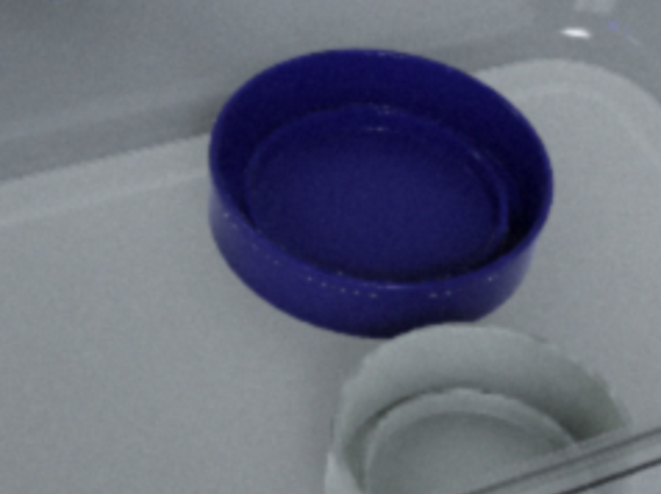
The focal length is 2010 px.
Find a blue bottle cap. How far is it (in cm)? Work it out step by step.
Pixel: (301, 201)
Opposite edges: (208, 192), (551, 192)
Apparent span = 551 - 208 = 343 px
True span ≈ 4.2 cm
Depth = focal length · true span / apparent span = 2010 · 4.2 / 343 = 24.6 cm
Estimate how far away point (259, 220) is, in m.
0.237
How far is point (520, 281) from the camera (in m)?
0.241
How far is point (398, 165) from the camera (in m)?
0.252
